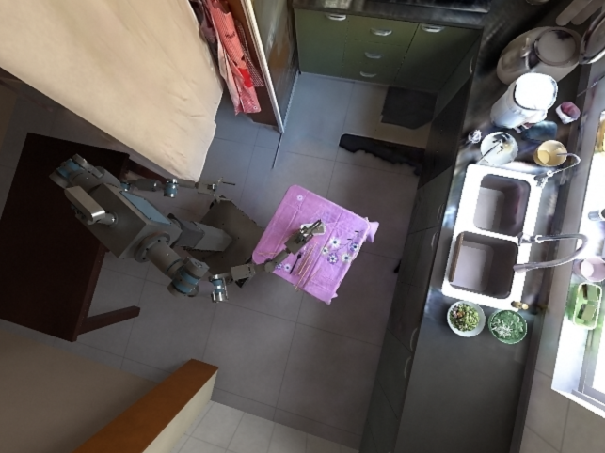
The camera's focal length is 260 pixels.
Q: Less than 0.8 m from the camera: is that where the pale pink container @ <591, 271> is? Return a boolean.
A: False
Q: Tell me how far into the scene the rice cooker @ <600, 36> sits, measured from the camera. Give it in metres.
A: About 1.47 m.
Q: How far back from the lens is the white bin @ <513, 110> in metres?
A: About 1.56 m.
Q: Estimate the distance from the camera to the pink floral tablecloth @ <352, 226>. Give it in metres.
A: About 1.80 m.
